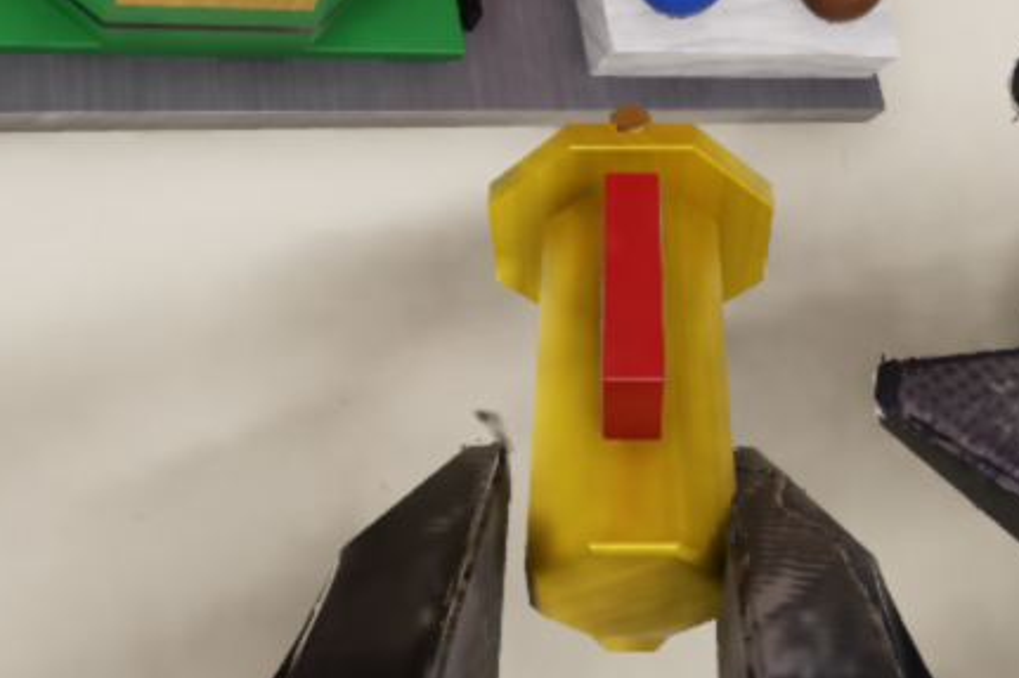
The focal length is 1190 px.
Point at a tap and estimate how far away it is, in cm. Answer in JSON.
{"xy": [651, 376], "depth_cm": 7.4}
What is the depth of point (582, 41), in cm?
18.6
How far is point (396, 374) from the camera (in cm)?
16.4
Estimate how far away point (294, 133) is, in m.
0.169
